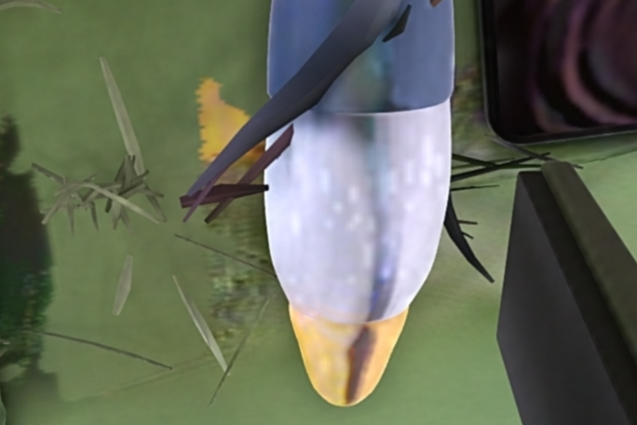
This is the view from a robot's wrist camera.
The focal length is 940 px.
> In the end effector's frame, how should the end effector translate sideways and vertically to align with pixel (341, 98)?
right 2.3 centimetres / down 1.8 centimetres
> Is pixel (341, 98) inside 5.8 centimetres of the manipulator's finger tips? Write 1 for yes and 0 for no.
0
